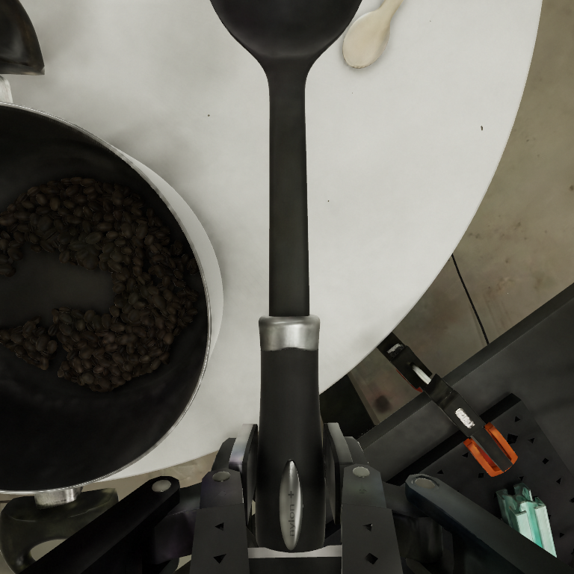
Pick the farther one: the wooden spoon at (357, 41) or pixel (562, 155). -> Pixel (562, 155).
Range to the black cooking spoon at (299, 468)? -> 13.3cm.
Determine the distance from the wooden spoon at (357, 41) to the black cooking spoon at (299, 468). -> 31.7cm.
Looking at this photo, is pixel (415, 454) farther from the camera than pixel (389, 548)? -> Yes.
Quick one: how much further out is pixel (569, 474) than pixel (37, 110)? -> 11.0cm.
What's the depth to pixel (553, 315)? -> 28.3cm.
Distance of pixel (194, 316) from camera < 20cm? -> No.
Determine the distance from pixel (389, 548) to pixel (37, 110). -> 24.7cm.
